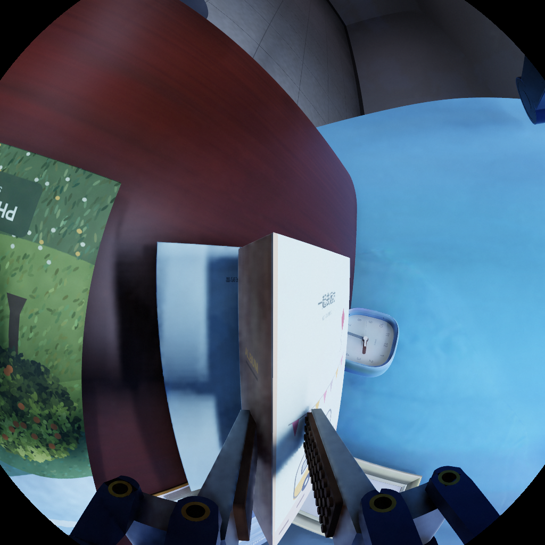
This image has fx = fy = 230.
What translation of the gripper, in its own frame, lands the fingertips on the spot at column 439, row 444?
right 25.8 centimeters, down 18.4 centimeters, forward 15.5 centimeters

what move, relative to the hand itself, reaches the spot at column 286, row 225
right 1.0 centimeters, up 13.0 centimeters, forward 12.6 centimeters

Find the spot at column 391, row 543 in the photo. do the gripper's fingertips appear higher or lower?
higher

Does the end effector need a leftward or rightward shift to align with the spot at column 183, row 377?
left

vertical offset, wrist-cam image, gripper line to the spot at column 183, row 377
up 1.4 centimeters

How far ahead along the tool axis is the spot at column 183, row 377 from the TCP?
3.0 centimeters

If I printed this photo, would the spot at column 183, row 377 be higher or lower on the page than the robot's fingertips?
higher

